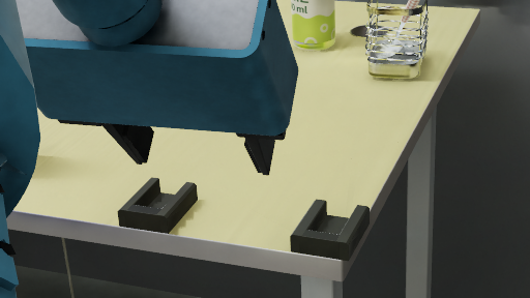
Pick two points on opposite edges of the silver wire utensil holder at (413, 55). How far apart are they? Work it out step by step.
Physical size ≈ 10.0 cm
Edge pixels: (396, 7), (396, 78)
Apparent size = 78 - 7 = 71 px
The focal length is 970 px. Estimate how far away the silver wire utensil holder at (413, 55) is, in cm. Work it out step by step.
Distance from the camera = focal length × physical size / apparent size = 970 × 10.0 / 71 = 136.6 cm
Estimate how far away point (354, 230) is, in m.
0.942
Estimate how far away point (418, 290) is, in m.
1.764
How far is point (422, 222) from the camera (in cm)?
170.1
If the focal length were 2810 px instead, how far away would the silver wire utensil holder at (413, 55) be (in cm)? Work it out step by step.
Distance from the camera = focal length × physical size / apparent size = 2810 × 10.0 / 71 = 395.8 cm
